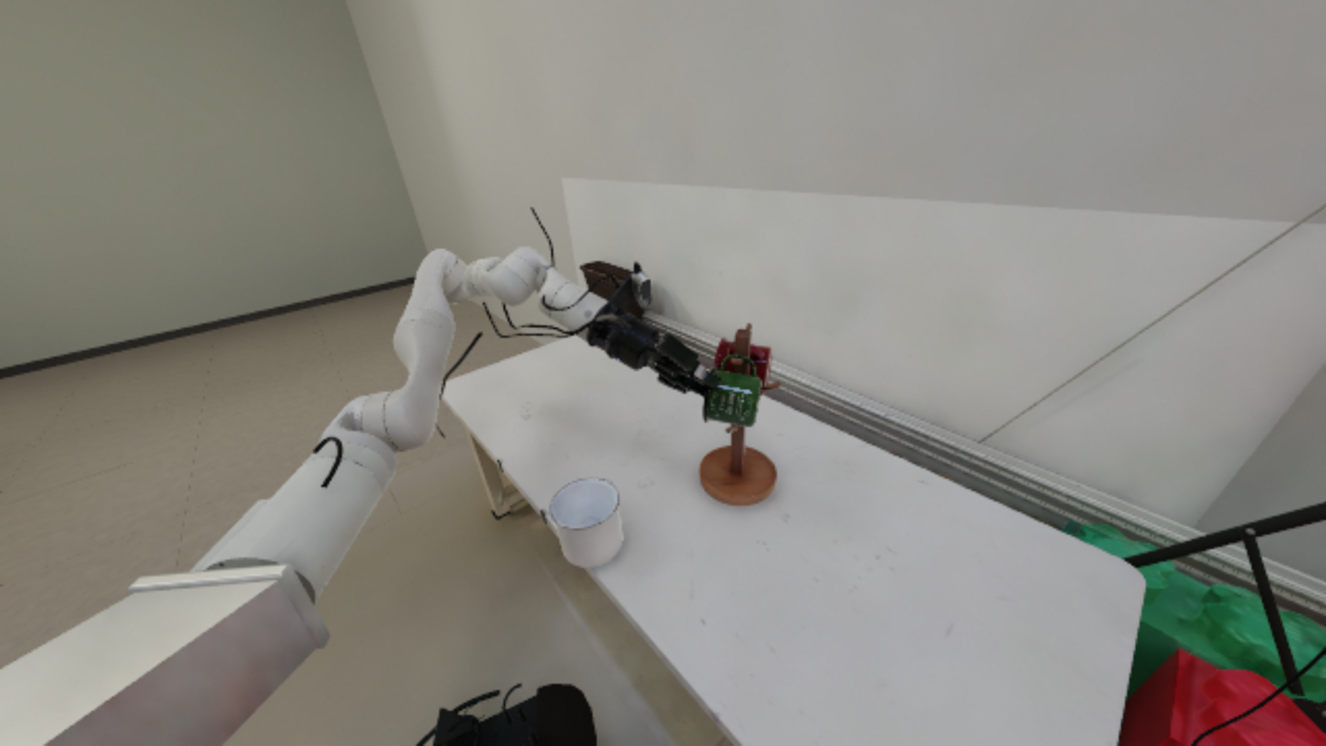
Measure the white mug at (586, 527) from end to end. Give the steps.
True size ≈ 13.8 cm
Edges: (582, 478), (590, 567)
Size in the image = √((590 − 582)² + (567 − 478)²) = 89 px
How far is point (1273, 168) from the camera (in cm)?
55.4
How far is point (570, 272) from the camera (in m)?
2.08
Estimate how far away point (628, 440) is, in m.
0.96
